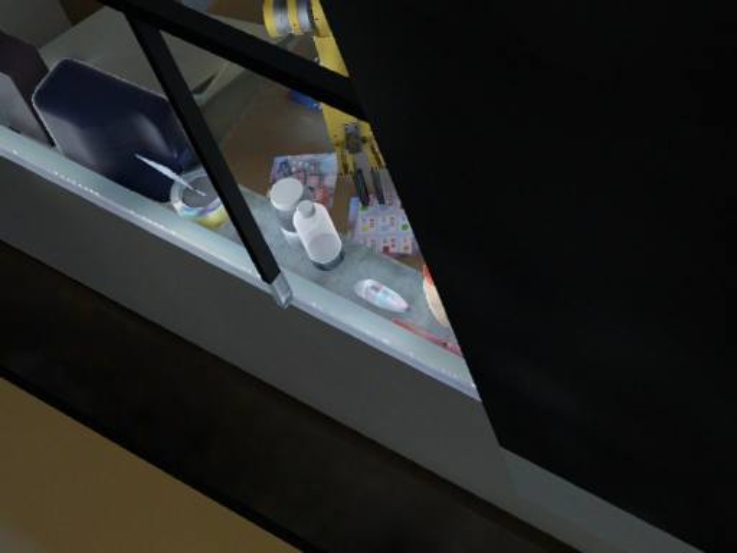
**quick q: the translucent white bottle near (318, 248) farther from cam than point (17, 383)? Answer yes or no.**
no

**quick q: point (334, 293) farther from cam than point (569, 51)? Answer yes or no.**
yes

**quick q: point (259, 248) farther from cam than point (484, 546)? Answer yes or no.**
no

**Can you estimate how far point (569, 51) is from the translucent white bottle near (318, 248)?**
Looks like 1.49 metres.

**How far does the camera sit from point (326, 509)?**
4.56 metres from the camera.

**Work out how far point (300, 503) is from the camera's viewpoint.**
4.58 metres or so.

**How far is point (17, 383) located from point (334, 293)?**
I'd say 1.49 metres.

